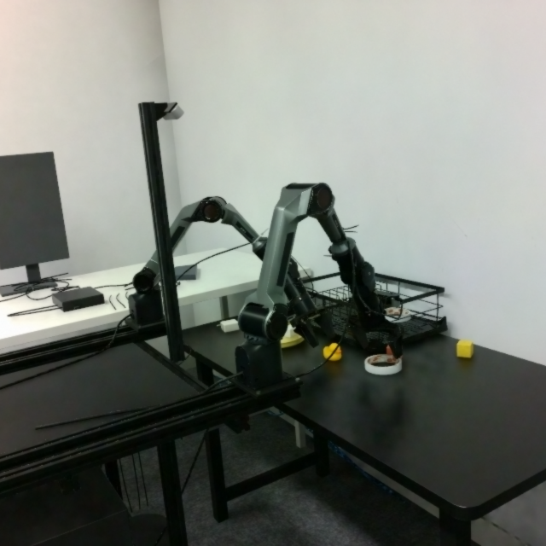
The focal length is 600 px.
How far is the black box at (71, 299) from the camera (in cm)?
207.6
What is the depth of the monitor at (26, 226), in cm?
236.7
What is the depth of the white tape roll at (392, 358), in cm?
148.3
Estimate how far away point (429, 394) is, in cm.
135.7
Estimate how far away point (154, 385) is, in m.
1.371
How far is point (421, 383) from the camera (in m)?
1.418
